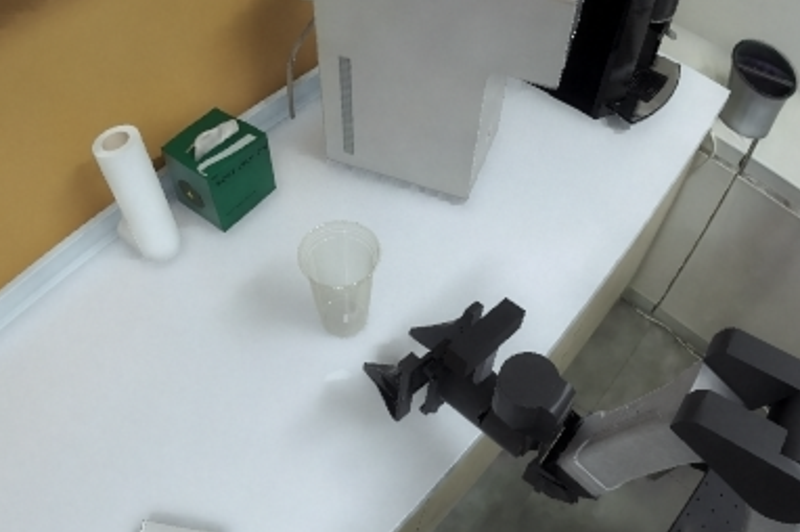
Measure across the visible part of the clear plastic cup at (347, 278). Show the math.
Physical size ≈ 7.5 cm
Edges: (307, 278), (372, 278)
Apparent size = 372 - 307 = 65 px
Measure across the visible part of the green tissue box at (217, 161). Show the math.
Physical size ≈ 15.5 cm
Edges: (188, 127), (255, 205)
Apparent size = sqrt((255 - 188)^2 + (205 - 127)^2) = 103 px
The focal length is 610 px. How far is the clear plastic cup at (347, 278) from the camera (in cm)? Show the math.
Depth = focal length * physical size / apparent size = 610 * 7.5 / 65 = 70.4 cm
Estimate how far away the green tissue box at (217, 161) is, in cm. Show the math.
Depth = focal length * physical size / apparent size = 610 * 15.5 / 103 = 91.8 cm
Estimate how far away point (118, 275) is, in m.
0.867
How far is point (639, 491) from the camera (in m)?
1.460
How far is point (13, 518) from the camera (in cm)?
65.7
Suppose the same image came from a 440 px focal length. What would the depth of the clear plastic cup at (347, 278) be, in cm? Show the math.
Depth = focal length * physical size / apparent size = 440 * 7.5 / 65 = 50.8 cm
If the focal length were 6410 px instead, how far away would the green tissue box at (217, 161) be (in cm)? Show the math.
Depth = focal length * physical size / apparent size = 6410 * 15.5 / 103 = 964.6 cm
